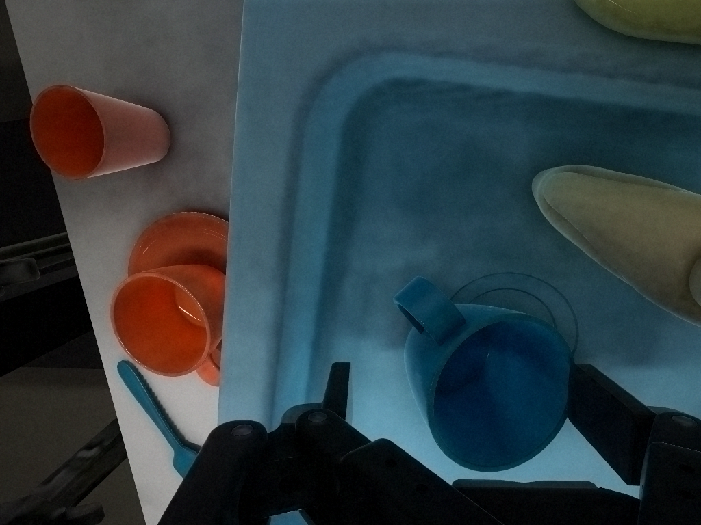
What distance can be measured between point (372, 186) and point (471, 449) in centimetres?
11.0

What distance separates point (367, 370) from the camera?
20.2 centimetres

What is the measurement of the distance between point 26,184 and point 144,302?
82.0 cm

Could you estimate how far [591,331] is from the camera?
0.17 metres

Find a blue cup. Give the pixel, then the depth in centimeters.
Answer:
(492,370), 18.6 centimeters

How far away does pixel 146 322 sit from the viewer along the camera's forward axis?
0.785ft

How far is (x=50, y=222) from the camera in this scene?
2.785 ft

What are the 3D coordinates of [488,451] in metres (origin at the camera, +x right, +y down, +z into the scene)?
(0.051, 0.071, 0.156)

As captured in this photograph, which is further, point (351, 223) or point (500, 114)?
point (351, 223)

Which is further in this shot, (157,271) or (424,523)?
(157,271)

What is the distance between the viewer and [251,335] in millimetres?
142

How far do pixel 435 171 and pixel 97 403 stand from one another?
54.63 inches

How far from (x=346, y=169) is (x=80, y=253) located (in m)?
0.20

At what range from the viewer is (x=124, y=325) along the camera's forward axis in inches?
8.93

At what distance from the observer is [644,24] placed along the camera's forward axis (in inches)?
3.52

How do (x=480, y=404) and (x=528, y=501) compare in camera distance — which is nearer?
(x=528, y=501)

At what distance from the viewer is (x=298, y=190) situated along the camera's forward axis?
129 millimetres

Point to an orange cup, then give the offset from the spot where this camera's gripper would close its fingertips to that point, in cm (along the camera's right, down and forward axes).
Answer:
(82, 147), offset (-17.8, -10.3, 5.3)

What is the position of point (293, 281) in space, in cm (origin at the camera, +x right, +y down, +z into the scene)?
(-2.0, 0.6, 14.5)
